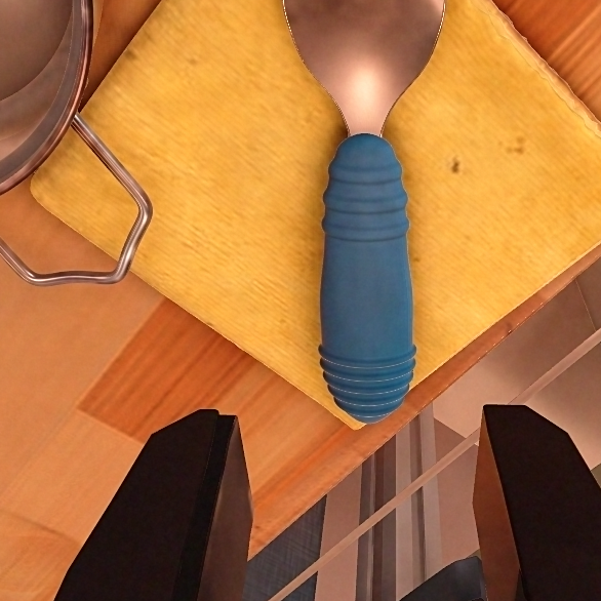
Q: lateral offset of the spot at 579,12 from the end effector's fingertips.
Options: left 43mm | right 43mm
right 43mm
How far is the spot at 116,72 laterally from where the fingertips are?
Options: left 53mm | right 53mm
left 53mm
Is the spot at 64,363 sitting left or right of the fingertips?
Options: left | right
left
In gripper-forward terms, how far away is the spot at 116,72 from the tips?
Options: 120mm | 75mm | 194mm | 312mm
75mm
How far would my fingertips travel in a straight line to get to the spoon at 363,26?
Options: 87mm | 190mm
87mm
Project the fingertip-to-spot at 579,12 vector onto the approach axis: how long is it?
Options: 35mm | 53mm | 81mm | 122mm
81mm
